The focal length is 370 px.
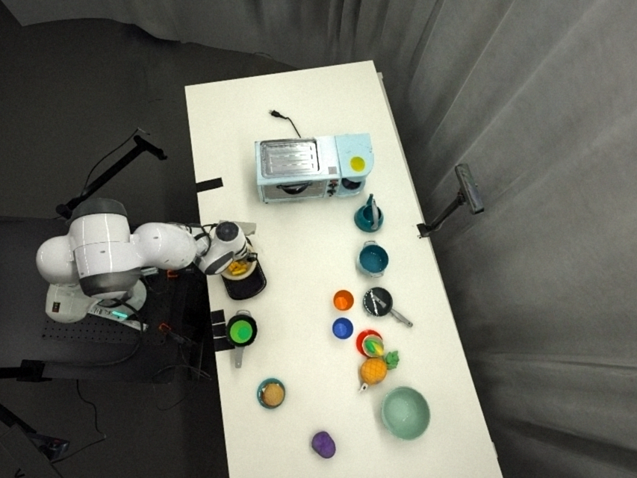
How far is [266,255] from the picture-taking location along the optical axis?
4.863ft

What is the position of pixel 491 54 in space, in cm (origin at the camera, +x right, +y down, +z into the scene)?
(57.8, -61.9, 125.6)

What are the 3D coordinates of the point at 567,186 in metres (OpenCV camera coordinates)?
(0.681, -0.145, 1.039)

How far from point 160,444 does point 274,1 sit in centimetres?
263.2

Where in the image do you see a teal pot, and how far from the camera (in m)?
[370,255], 1.510 m

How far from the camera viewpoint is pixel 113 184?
2367 millimetres

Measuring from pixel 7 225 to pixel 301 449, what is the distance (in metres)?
1.440

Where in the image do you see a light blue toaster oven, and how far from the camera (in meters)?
(340,164), 1.395 meters

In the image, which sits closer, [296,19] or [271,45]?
[296,19]

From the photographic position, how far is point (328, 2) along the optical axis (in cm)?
214.3

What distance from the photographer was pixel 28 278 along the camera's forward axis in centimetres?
137.0

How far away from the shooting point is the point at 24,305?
4.385 feet

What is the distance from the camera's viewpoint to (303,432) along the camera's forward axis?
1.295 meters

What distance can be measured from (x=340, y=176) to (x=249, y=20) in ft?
5.790

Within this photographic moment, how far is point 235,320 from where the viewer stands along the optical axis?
1.371 m

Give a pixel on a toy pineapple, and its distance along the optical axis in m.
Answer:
[372, 373], 1.296 m

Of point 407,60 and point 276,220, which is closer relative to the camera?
point 276,220

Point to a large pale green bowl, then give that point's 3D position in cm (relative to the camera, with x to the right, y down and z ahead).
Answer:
(406, 414), at (31.4, 63.0, 133.2)

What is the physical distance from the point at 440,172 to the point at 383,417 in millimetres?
1128

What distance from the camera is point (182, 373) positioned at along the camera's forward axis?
80.53 inches

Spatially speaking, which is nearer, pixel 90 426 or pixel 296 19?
pixel 90 426

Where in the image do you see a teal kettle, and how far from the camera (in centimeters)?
(368, 219), 155.7 centimeters
